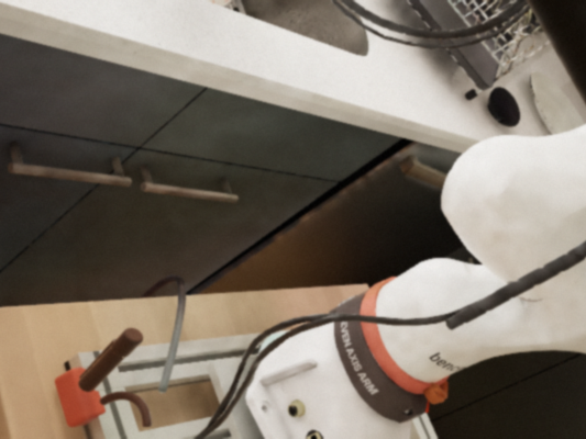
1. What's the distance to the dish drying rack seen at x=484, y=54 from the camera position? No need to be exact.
1.4 meters
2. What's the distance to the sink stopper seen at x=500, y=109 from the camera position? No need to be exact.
1.5 meters
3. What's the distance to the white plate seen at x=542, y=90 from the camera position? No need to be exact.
1.8 meters
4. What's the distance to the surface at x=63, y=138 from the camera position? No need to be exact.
1.0 meters
